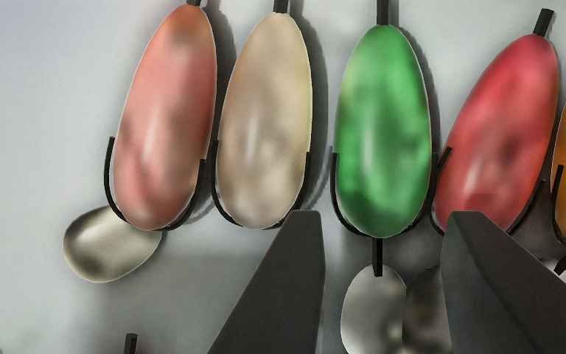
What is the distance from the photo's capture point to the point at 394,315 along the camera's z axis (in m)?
0.112

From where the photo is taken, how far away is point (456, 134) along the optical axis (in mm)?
103

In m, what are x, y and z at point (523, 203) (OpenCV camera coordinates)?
(0.038, 0.004, 0.103)

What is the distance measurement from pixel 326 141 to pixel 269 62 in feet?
0.061

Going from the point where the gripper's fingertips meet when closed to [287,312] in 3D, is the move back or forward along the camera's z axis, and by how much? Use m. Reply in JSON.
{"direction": "back", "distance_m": 0.025}

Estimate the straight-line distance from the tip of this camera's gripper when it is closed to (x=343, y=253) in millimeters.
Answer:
21

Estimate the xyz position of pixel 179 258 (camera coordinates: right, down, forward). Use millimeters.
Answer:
(-18, 14, 115)

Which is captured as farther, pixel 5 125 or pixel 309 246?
pixel 5 125

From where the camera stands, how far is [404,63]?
0.101m

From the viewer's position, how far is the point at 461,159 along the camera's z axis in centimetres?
10.2

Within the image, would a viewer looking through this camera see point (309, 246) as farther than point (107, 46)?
No

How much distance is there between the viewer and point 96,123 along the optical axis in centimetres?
11.1

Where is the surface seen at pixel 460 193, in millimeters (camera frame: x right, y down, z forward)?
(27, 3, 102)

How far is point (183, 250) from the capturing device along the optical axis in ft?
0.376

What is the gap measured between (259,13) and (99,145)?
0.114 feet

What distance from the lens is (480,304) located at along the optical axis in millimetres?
77

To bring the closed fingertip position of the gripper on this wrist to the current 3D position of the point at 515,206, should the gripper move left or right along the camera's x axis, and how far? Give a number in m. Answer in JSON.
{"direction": "right", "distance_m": 0.022}

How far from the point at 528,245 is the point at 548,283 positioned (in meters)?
0.042

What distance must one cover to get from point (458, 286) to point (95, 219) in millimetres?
61

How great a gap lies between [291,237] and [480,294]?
2.3 cm

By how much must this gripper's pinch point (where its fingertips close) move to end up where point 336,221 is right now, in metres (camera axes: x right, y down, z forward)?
(-0.005, -0.001, 0.020)

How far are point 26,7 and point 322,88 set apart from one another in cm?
5.0

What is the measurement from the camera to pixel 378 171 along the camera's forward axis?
0.330ft

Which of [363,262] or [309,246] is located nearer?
[309,246]

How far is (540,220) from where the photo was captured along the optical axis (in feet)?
0.370
